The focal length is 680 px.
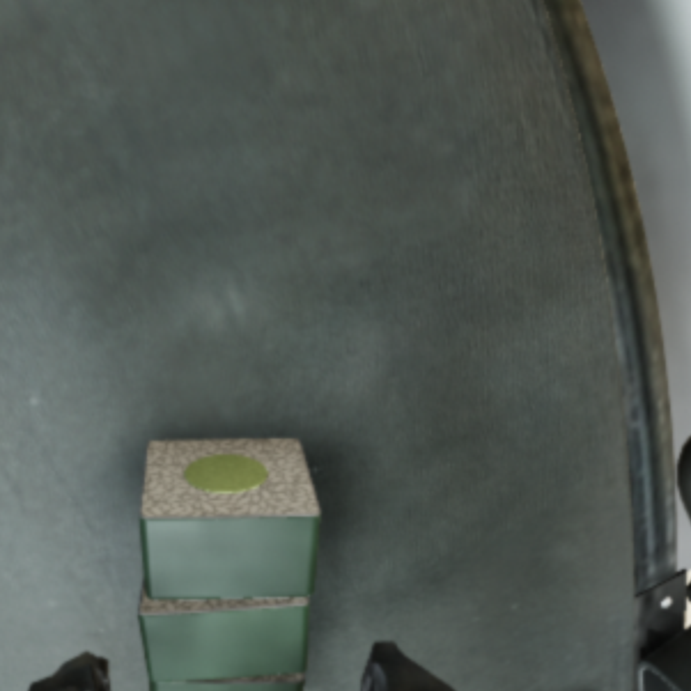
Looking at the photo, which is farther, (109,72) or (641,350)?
(641,350)

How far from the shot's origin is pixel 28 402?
0.150 meters

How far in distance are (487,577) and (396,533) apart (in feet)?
0.117

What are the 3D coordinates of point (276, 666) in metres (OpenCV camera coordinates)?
(-0.014, 0.072, 0.140)

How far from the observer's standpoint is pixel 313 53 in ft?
0.461

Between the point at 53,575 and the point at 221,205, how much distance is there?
0.109m

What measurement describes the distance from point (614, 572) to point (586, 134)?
133 mm

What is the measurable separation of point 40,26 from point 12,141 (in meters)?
0.027

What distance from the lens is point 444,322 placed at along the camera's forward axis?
16.5cm

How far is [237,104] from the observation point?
141 mm

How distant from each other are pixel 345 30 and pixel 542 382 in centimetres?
9.9

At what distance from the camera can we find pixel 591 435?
18.3cm

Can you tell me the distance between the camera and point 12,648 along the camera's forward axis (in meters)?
0.170

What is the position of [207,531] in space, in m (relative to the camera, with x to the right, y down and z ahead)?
(-0.027, 0.036, 0.127)

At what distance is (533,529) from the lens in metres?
0.189

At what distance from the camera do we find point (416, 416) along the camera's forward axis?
0.560 ft

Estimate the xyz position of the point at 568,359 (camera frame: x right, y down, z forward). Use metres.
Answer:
(0.059, 0.002, 0.174)

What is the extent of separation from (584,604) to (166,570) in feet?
0.471

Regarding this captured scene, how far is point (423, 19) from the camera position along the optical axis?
0.143 m
